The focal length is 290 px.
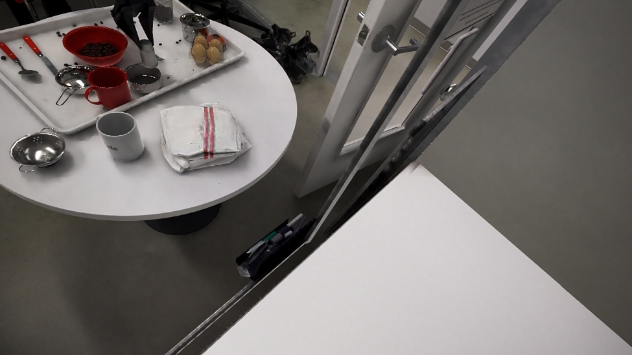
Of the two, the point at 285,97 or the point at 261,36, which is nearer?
the point at 285,97

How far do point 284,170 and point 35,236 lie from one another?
118.2cm

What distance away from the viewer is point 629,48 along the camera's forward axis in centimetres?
116.5

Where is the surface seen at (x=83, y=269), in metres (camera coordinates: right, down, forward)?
(-0.977, 0.385, 1.192)

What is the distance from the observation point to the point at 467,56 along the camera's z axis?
4.720 ft

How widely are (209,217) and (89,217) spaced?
79.8cm

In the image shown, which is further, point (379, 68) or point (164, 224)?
point (164, 224)

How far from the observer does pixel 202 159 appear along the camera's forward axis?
0.759 meters

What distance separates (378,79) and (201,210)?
103.8 cm

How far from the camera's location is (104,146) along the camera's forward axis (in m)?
0.744

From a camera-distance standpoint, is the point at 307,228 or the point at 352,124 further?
the point at 352,124

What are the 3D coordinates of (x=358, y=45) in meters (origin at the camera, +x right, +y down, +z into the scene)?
(0.134, -0.419, 0.917)

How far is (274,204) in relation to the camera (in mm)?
1603

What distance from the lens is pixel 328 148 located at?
1.344 metres

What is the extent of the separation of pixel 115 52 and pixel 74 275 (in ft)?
3.015

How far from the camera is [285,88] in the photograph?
1.062 m

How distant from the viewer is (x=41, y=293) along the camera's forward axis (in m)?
1.109

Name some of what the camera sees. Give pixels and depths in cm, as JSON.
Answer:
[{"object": "light grey mug", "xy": [122, 124], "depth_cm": 73.1}, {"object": "towel", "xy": [210, 139], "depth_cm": 75.6}, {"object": "red mug", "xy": [111, 94], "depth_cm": 76.5}, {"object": "red bowl", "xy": [77, 37], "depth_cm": 87.4}, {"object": "grey shaker bottle", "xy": [148, 53], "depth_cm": 81.5}, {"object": "steel colander", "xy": [37, 151], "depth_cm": 68.1}]
